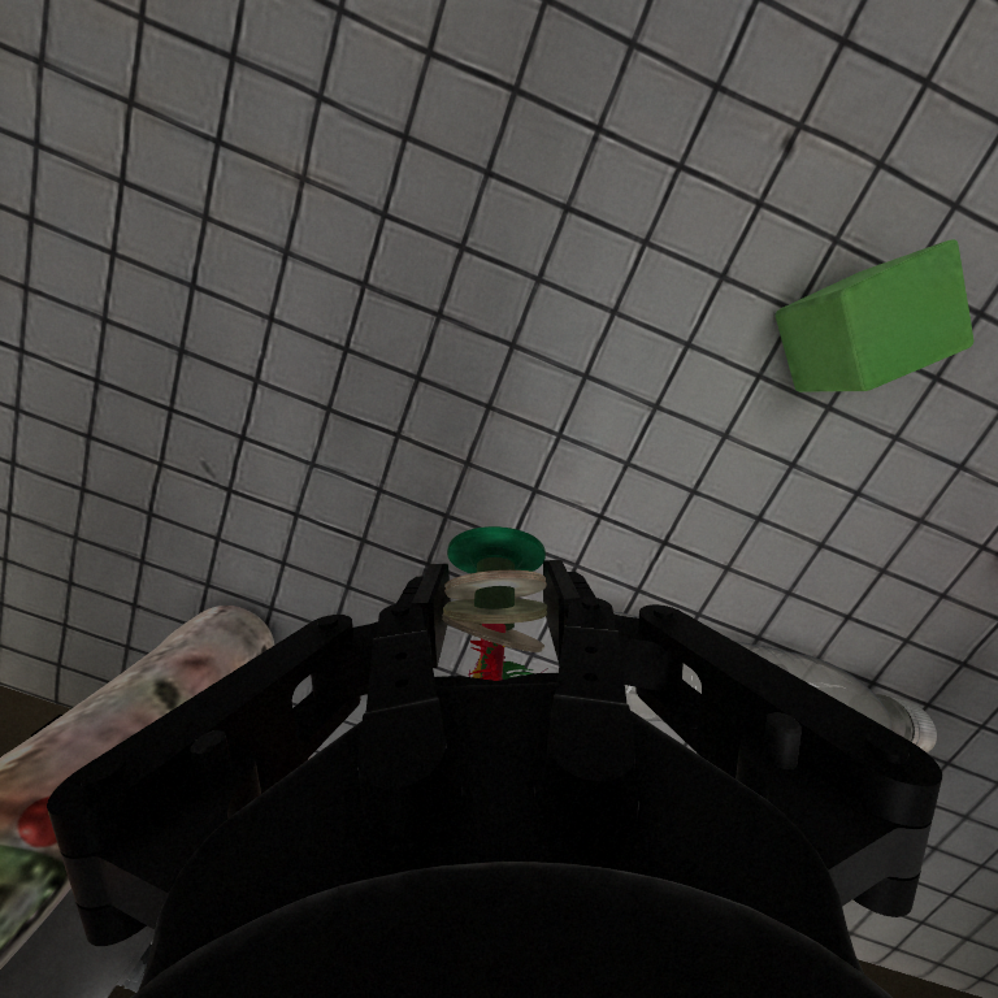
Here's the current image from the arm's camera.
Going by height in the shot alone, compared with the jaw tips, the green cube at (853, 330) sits higher.
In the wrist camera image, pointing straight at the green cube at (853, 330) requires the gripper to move up.
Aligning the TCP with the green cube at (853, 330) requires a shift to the right.
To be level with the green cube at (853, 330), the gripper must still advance 4.9 centimeters.
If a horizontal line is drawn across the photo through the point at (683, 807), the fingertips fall above it.
